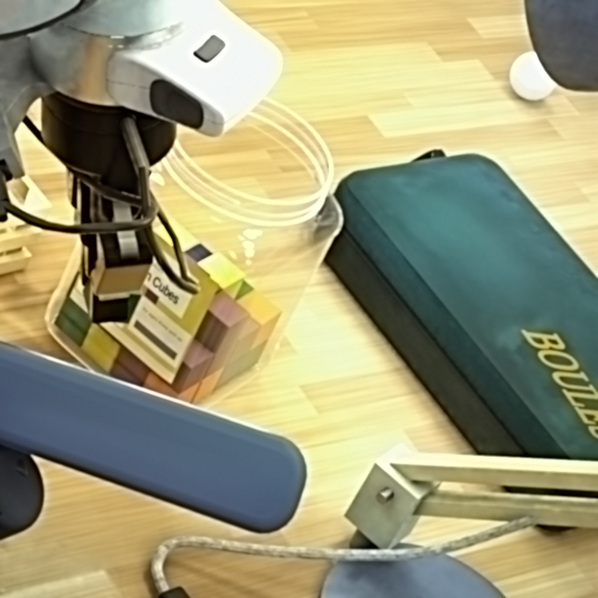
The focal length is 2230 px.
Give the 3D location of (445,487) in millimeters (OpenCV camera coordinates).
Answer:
(99, 128, 1513)

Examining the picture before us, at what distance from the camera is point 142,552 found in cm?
136.4

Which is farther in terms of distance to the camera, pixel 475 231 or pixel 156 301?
pixel 475 231

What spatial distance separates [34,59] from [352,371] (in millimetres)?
466

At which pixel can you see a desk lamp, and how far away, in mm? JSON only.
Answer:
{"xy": [395, 476], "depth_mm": 1378}

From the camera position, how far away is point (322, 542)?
1.430m

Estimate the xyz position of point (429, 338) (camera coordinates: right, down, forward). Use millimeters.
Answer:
(91, 28, 1559)

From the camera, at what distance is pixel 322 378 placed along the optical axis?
1.548 m

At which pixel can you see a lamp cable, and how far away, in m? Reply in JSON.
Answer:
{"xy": [162, 553], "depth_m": 1.351}

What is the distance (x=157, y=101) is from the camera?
3.756 feet

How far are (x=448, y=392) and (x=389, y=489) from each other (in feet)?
0.622

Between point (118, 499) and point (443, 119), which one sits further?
point (443, 119)

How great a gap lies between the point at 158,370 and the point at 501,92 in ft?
1.959

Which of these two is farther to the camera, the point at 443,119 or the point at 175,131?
the point at 443,119

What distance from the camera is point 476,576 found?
1451mm

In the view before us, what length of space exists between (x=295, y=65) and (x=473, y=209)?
256mm

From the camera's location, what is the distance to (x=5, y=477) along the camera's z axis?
739mm

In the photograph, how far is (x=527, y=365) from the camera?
152.9 centimetres

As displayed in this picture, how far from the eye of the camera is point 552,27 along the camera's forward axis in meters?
1.198
